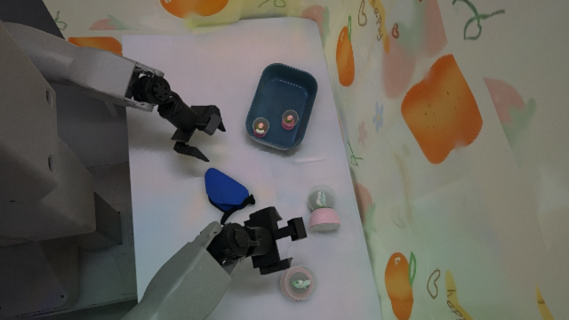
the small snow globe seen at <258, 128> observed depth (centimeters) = 114.3
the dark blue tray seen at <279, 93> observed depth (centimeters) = 125.1
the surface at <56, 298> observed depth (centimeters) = 133.5
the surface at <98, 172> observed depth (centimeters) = 159.6
